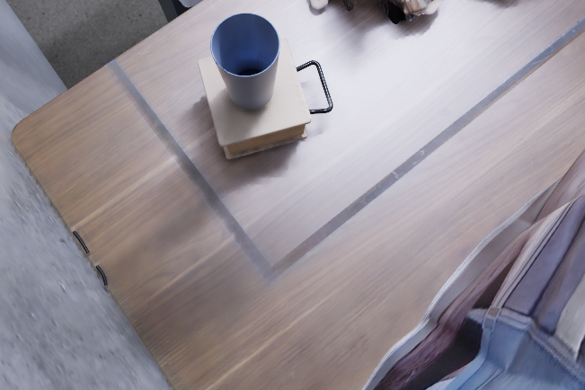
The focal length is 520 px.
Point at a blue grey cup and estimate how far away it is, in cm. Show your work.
Location: (234, 40)
Edges: (214, 61), (278, 61)
Span in pixels = 278 - 214 = 64 px
Real span ~ 8.1 cm
Depth = focal length * real span / span in pixels = 520 * 8.1 / 64 = 65.8 cm
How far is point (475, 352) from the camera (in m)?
0.64
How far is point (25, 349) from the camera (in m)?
0.54
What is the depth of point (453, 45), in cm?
96.0
